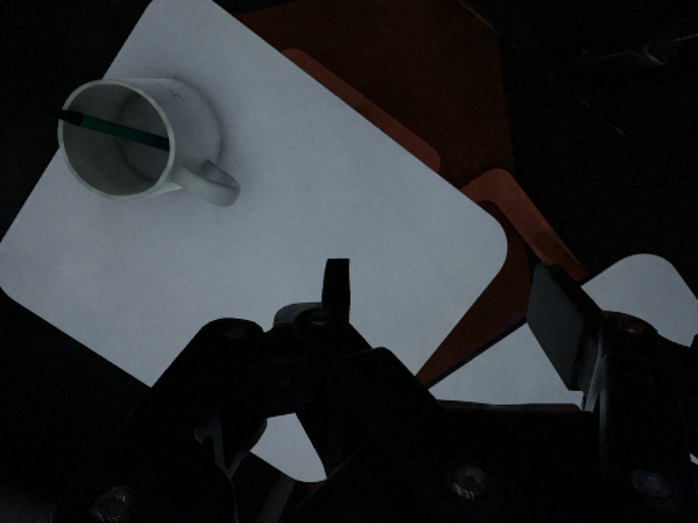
estimated depth of point (387,8) = 103.1 cm.
real distance point (387,8) to point (265,4) = 23.9 cm.
estimated depth of point (457,66) = 105.6 cm.
distance from camera to point (390,501) = 7.8 cm.
point (97,78) to point (618,98) straight line = 101.7 cm.
depth difference (point (618,98) farther than point (312,471)) = 39.5 cm.
